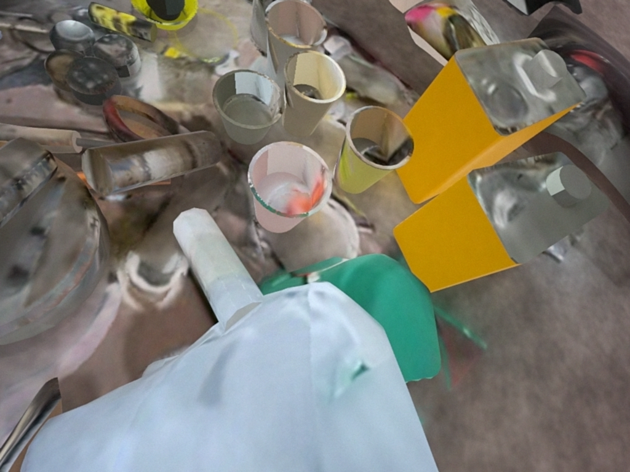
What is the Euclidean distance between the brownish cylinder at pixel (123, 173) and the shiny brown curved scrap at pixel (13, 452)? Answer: ~8.6 in
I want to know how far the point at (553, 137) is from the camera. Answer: 20.1 in or so.
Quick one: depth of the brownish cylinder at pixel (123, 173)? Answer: Maybe 12.6 in.
